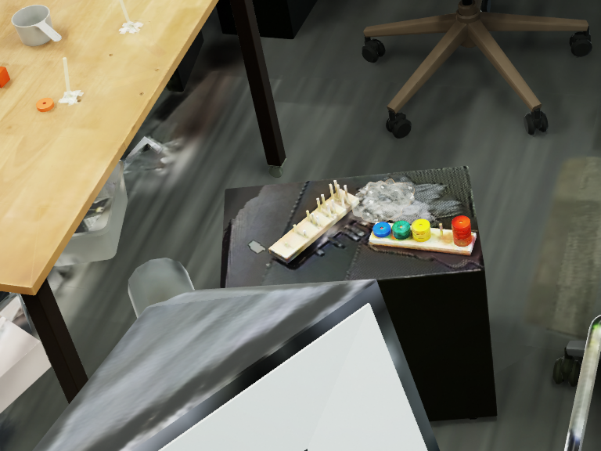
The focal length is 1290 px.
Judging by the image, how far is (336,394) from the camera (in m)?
1.04

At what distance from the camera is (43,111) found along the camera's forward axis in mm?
2663

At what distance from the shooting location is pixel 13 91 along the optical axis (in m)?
2.74

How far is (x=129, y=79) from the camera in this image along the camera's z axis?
8.869ft

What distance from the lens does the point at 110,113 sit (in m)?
2.62

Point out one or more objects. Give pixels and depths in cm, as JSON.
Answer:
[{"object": "grey measuring scoop", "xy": [33, 34], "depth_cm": 282.3}, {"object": "stacking board", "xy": [442, 243], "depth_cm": 253.1}, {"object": "wooden pegboard", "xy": [303, 234], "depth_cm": 261.2}, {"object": "white peg stand", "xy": [66, 99], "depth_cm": 268.2}]

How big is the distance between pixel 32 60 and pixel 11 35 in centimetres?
12.9

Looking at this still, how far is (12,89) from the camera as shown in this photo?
9.005 ft

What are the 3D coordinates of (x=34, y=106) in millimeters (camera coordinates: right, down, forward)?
(-552, -248, 2687)

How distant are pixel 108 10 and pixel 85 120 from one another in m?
0.40

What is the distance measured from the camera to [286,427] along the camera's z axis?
1017mm

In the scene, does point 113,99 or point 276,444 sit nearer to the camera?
point 276,444

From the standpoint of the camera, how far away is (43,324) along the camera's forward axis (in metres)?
2.43

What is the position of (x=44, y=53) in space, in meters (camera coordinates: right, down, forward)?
(-0.559, -0.376, 2.826)

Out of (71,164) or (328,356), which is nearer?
(328,356)

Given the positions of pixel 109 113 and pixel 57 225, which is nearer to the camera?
pixel 57 225

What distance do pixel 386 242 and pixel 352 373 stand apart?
1528 mm

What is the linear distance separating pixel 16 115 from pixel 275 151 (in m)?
0.92
